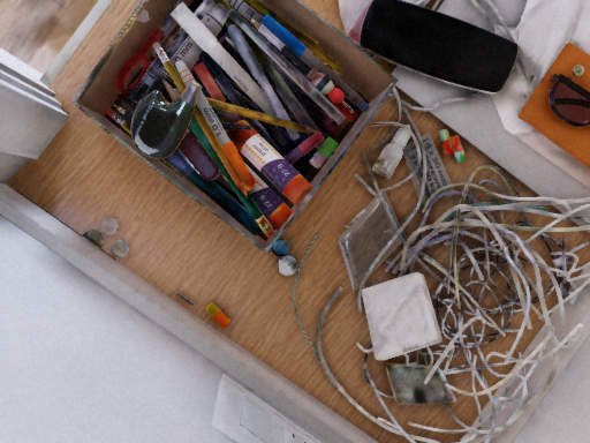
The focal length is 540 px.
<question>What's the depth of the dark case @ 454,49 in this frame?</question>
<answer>56 centimeters</answer>
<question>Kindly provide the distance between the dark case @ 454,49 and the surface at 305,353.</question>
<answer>36 centimeters</answer>
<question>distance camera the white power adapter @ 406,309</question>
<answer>56 centimeters</answer>
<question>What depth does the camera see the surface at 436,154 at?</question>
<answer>61 centimeters</answer>
